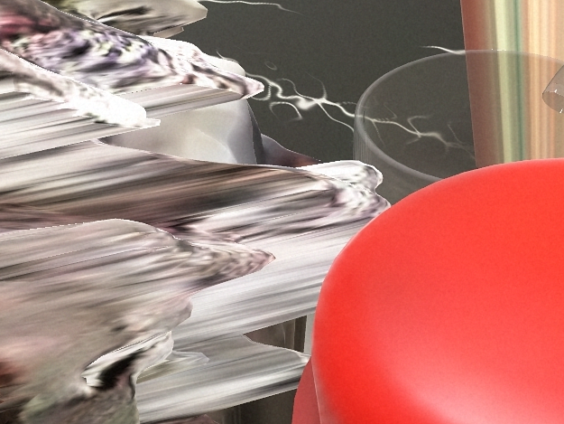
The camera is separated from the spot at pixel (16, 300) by 0.260 metres.
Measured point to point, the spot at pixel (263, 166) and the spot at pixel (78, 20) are 0.057 metres apart.
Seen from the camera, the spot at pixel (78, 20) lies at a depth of 0.260 metres.
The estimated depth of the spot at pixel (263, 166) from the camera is 0.263 metres.
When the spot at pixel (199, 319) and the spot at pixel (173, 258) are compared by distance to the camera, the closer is the spot at pixel (173, 258).
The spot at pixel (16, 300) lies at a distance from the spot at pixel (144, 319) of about 0.031 metres.
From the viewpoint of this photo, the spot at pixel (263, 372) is 0.297 metres away.
